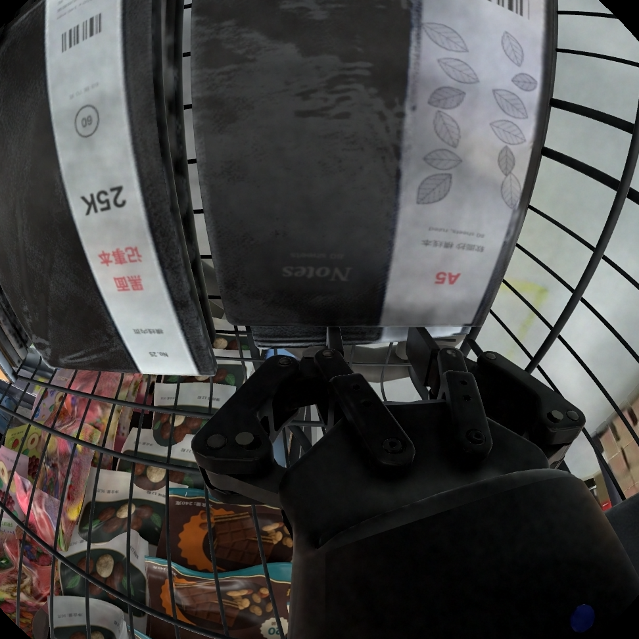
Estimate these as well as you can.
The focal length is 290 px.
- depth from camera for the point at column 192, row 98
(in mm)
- 78 millimetres
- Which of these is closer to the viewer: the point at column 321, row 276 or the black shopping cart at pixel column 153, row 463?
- The point at column 321, row 276
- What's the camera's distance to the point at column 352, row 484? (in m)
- 0.065 metres
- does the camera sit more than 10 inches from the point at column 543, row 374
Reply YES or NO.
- NO
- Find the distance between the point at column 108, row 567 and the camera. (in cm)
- 18.0 centimetres
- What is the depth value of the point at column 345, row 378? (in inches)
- 3.9 inches
